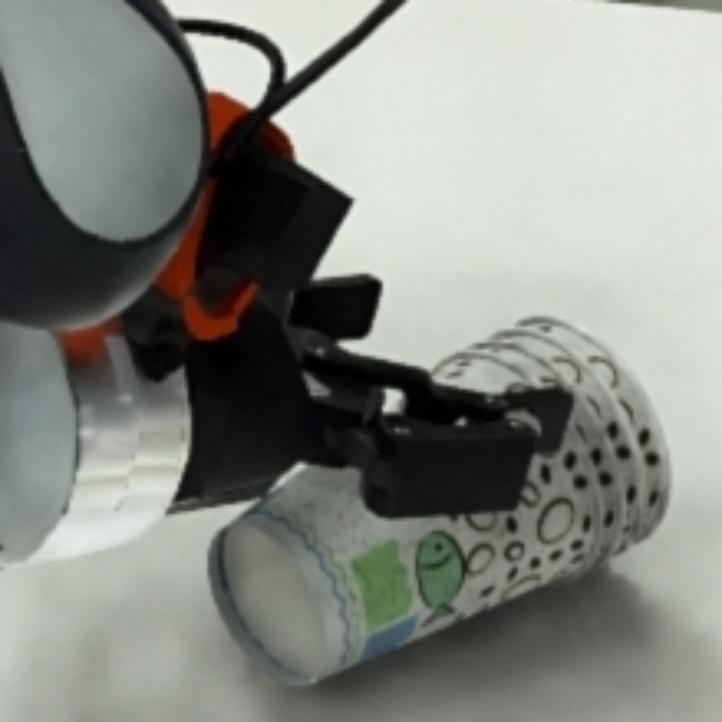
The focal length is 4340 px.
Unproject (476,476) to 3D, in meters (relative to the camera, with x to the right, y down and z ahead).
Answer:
(0.036, 0.036, 1.359)

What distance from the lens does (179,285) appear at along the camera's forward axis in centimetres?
128.6

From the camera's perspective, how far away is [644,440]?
148.2 cm

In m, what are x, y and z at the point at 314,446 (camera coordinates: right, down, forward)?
(-0.014, 0.027, 1.356)

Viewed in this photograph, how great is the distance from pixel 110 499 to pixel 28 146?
6.76 inches

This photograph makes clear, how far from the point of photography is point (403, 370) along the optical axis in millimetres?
1380

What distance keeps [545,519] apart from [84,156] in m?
0.35

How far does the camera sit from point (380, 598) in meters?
1.42

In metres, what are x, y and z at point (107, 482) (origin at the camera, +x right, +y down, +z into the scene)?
(-0.075, 0.036, 1.284)

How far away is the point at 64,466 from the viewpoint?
1.27 meters

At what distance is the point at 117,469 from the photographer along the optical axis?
1.28 m

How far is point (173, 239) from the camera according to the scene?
1.19 m

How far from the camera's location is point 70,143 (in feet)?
3.78

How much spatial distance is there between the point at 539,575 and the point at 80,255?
353 mm

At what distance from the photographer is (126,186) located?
1.16 m

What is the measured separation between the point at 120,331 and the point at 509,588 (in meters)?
0.23
